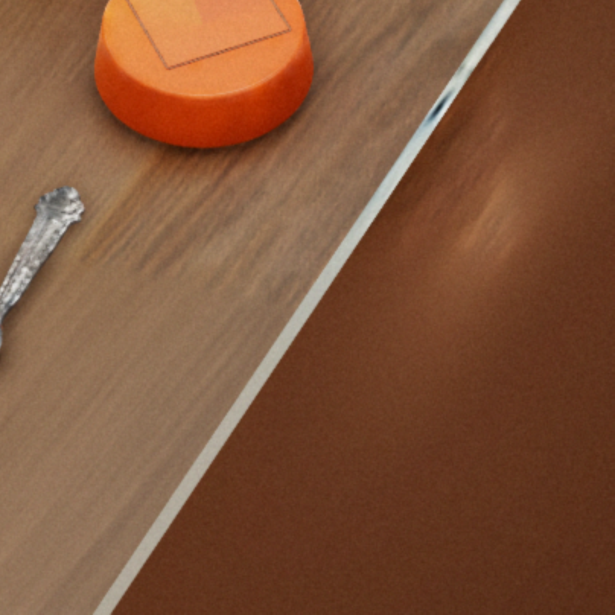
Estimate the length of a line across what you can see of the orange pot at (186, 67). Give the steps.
Actual size ≈ 8.2 cm
Edge pixels: (108, 1), (304, 21)
Size in pixels = √((304 - 108)² + (21 - 1)²) = 197 px
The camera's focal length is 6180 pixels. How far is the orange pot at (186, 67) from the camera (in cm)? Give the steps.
Depth = focal length · actual size / size in pixels = 6180 · 8.2 / 197 = 257.2 cm
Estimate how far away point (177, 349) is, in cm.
247.2
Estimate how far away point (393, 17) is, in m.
2.597
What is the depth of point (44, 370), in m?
2.469
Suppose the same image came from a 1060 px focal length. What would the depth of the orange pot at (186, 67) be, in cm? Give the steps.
Depth = focal length · actual size / size in pixels = 1060 · 8.2 / 197 = 44.1 cm
